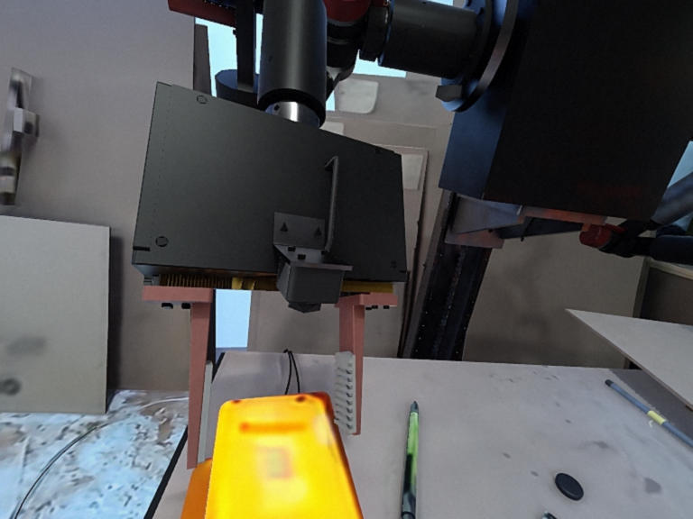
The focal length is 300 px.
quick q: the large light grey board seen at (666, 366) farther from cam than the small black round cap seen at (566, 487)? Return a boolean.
True

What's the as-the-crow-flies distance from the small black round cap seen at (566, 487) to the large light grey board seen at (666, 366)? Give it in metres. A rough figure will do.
Straight line: 0.33 m.

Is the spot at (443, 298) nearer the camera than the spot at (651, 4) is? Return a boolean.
False

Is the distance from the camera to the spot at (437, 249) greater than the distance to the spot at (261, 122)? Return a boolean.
True

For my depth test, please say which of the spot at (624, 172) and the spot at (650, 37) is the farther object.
The spot at (624, 172), by depth.

